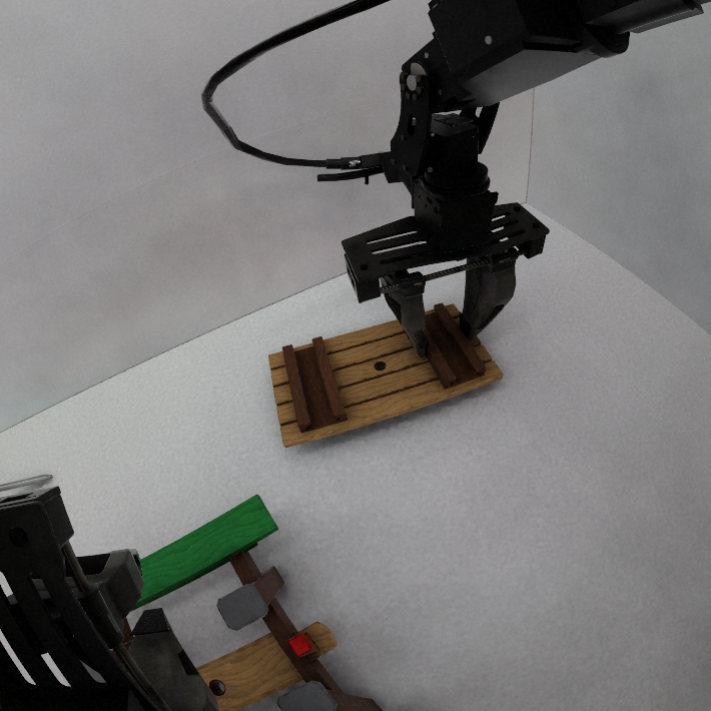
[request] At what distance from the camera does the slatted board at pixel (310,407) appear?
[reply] 309 mm.
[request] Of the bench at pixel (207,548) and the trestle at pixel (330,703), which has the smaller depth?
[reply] The trestle.
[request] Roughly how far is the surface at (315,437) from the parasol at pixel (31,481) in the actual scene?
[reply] 346 mm.
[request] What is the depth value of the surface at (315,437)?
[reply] 293 mm.
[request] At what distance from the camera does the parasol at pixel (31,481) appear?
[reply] 309 mm.
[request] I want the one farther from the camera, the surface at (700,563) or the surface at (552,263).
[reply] The surface at (552,263).
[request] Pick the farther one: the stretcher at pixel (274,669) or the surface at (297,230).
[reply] The surface at (297,230).
